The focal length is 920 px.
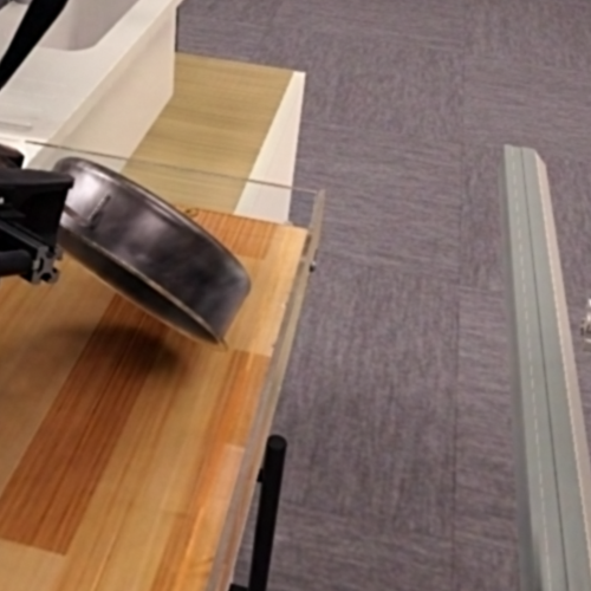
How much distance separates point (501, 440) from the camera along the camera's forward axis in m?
1.242

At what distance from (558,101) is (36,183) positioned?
2014 mm

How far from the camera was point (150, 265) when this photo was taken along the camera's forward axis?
1.036 ft

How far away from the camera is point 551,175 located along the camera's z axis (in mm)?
1827

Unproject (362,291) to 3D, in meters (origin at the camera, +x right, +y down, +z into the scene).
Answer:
(0.103, -0.009, 1.459)

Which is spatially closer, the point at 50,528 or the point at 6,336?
the point at 50,528

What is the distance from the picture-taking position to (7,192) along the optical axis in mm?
253

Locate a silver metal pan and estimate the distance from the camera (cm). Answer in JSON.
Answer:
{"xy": [145, 265], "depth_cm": 31.5}

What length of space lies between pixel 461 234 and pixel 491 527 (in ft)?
2.034

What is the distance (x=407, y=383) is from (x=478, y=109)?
0.940 metres

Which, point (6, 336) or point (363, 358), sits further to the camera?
point (363, 358)

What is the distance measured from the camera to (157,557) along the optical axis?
1.043ft

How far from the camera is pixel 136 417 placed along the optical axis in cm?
36.6

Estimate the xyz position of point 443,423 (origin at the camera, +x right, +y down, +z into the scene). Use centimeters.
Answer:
(19.0, 16.3, 125.2)

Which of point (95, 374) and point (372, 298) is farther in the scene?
point (372, 298)

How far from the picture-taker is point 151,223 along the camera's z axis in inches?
12.47

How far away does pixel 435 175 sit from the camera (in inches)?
70.06

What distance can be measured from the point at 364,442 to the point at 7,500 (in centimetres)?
90.7
